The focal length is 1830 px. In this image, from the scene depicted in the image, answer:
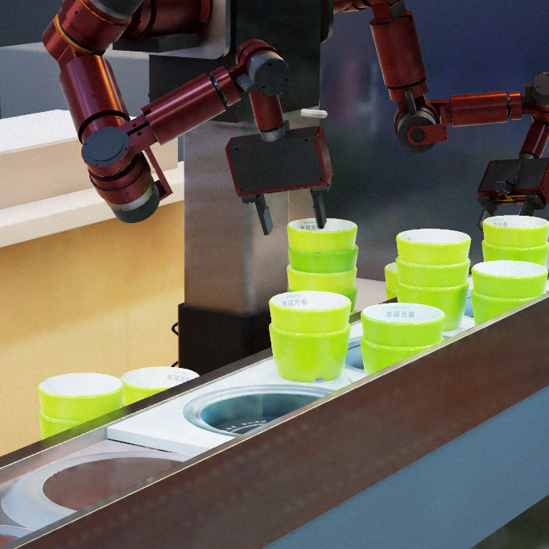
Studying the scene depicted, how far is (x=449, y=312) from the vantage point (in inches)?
106.49

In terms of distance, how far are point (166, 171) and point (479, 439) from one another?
8.251ft

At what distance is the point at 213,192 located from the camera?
3258 millimetres

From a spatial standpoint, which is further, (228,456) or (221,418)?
(221,418)

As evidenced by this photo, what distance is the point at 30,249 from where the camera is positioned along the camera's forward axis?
14.407ft

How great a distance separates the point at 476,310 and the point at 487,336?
26.2cm

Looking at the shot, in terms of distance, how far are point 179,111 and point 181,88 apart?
0.131 ft

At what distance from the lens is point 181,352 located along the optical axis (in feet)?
10.993

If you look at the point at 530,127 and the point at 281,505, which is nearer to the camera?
the point at 281,505

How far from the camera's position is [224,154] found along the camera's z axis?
10.598 ft

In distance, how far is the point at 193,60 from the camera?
3.148 metres

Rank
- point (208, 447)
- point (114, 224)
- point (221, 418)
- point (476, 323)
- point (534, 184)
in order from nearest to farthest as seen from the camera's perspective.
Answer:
point (208, 447)
point (221, 418)
point (476, 323)
point (534, 184)
point (114, 224)

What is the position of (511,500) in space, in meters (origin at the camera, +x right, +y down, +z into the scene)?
(0.330, 0.314, 2.542)

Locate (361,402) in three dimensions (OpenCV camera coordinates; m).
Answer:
(0.101, 0.149, 2.126)

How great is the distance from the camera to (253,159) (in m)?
2.827

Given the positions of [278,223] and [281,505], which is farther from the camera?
[278,223]

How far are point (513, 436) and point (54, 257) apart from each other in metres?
2.151

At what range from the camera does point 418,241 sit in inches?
105.57

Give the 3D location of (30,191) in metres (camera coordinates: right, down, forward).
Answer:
(-0.585, -0.198, 4.375)

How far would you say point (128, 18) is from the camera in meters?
2.889

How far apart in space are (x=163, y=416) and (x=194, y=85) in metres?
0.615

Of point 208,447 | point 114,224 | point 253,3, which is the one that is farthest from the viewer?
point 114,224

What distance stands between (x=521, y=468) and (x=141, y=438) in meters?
0.613
